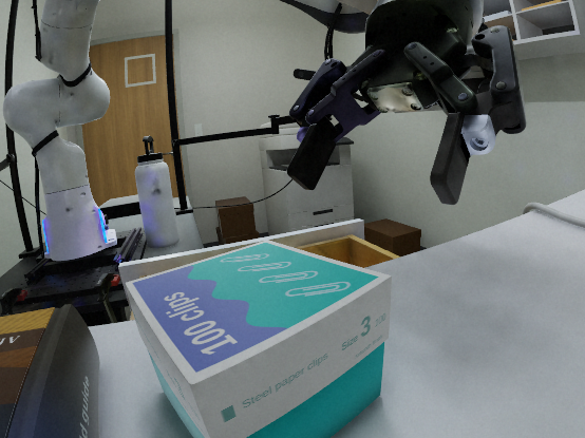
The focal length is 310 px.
- farther target (the point at (x=473, y=359), the power cord seen at (x=584, y=223)): power cord seen at (x=584, y=223)
- range to the white bottle seen at (x=153, y=216) (cm): 71.9
- the point at (x=584, y=256) distance to camera (cm): 19.0
- the point at (x=307, y=244) / the white bottle seen at (x=153, y=216) distance (cm): 40.6
